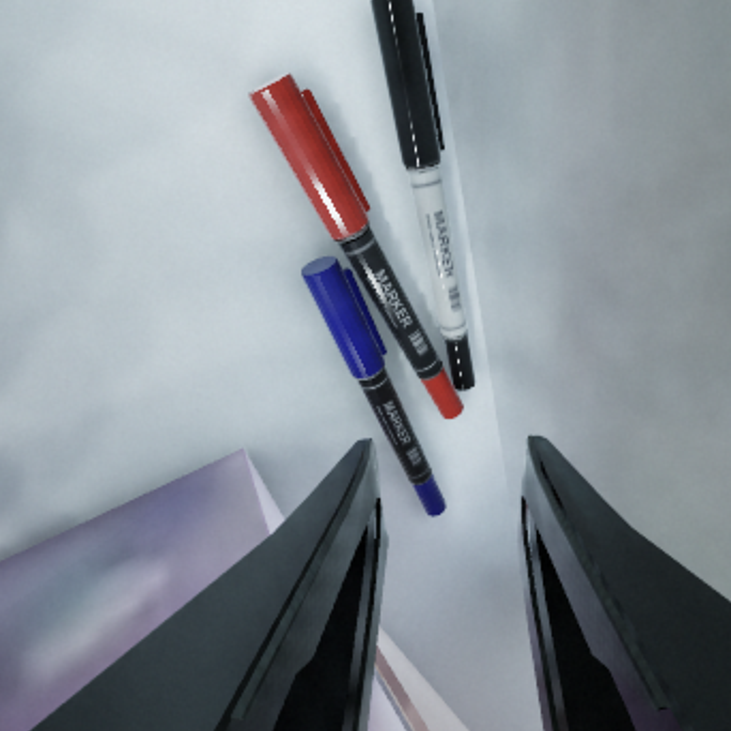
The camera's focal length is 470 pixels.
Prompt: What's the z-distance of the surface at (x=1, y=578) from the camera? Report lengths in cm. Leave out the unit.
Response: 17.3

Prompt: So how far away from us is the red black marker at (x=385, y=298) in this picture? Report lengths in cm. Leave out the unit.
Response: 16.4

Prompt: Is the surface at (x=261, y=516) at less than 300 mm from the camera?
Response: yep

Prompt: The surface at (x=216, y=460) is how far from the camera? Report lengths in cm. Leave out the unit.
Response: 18.7

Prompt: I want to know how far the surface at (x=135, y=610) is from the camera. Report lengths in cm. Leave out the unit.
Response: 15.1

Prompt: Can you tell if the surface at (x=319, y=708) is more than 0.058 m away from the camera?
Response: yep

